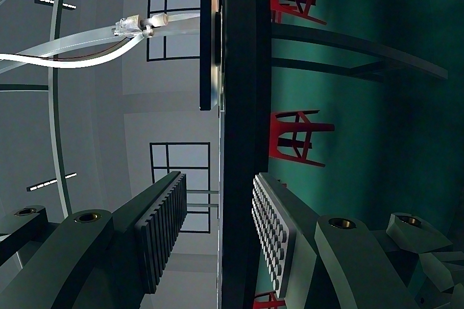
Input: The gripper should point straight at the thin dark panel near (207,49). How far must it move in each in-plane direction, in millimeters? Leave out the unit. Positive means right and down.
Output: (-9, -88)
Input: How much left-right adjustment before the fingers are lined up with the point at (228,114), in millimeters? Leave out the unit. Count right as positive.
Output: 6
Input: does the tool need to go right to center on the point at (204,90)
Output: no
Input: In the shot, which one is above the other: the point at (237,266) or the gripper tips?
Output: the gripper tips
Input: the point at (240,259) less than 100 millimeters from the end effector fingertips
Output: no
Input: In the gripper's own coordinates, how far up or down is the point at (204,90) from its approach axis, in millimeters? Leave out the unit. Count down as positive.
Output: -59
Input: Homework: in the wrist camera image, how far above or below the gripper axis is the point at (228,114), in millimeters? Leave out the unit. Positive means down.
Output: -44
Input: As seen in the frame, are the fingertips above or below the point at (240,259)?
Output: above
